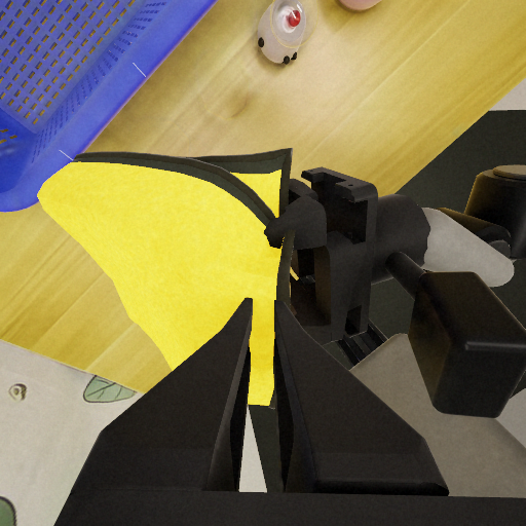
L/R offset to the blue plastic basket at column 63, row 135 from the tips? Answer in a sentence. The side-to-side move that centers the gripper on the blue plastic basket is 5.7in to the left.
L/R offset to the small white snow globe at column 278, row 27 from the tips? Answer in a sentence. The side-to-side move that centers the gripper on the small white snow globe at column 278, row 27 is 0.4in to the right.
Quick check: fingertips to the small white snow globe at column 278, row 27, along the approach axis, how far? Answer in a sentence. Measured along the approach axis, the fingertips are short of the small white snow globe at column 278, row 27 by 8.6in.
